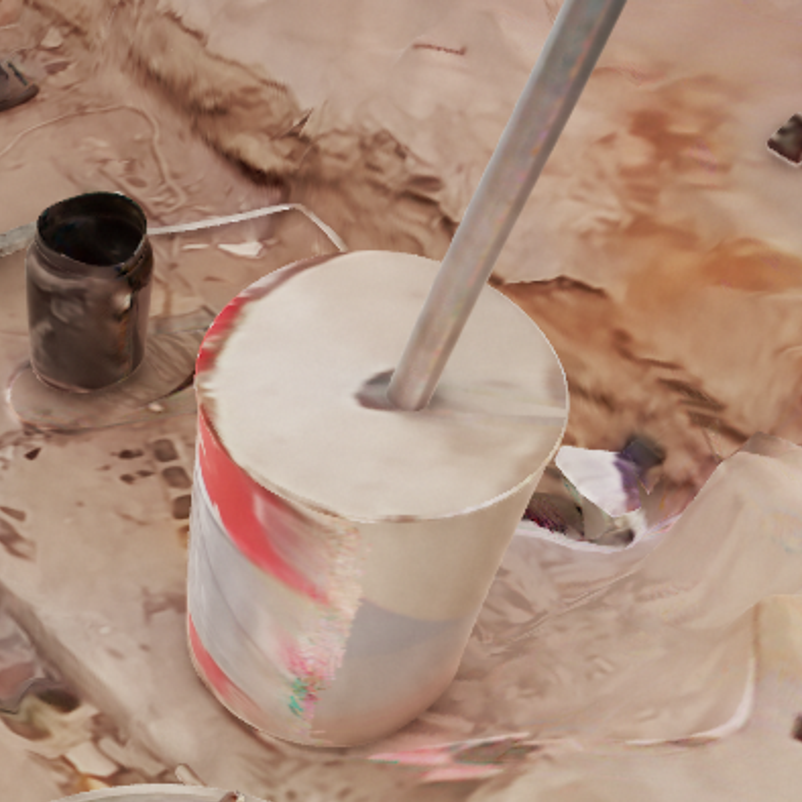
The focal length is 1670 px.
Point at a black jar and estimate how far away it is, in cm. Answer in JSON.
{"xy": [84, 336], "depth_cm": 165.2}
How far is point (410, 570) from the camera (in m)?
1.215
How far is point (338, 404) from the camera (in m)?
1.233
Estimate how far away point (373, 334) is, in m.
1.282
